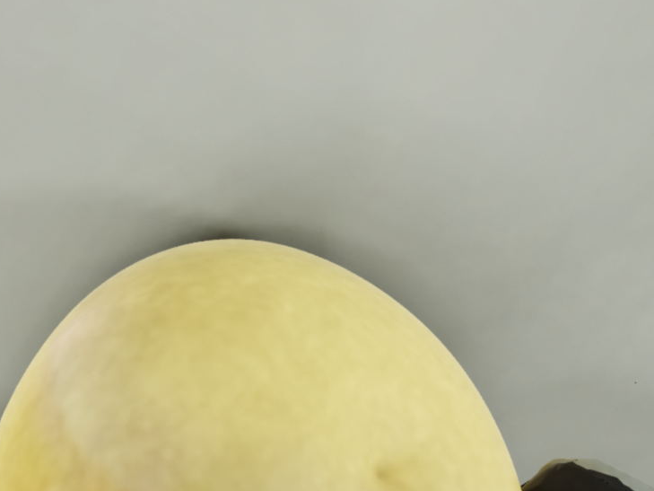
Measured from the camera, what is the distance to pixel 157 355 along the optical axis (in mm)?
101

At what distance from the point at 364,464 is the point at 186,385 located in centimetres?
2.2

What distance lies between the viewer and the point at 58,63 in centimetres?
12.8

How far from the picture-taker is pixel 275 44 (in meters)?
0.131

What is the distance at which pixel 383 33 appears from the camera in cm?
13.2

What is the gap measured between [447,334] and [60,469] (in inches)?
3.11

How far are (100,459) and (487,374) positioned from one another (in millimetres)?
86

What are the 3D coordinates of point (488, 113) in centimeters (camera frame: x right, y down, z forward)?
(2.3, -1.9, 14.1)

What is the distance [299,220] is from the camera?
14.5cm

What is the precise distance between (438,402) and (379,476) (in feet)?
0.039

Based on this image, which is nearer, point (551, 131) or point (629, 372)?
point (551, 131)

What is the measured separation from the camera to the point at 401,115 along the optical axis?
0.456ft

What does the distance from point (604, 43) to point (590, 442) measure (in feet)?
0.247

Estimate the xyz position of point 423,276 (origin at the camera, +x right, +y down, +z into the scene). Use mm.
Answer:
(15, 5, 154)

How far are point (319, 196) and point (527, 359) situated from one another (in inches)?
1.91

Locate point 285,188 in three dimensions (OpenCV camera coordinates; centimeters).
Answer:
(-0.6, -0.8, 14.2)

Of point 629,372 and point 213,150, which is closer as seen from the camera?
point 213,150

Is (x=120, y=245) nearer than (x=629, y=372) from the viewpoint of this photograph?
Yes

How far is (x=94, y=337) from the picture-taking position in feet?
0.348

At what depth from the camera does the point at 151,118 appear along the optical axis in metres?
0.133

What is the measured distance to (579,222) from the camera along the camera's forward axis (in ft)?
0.501
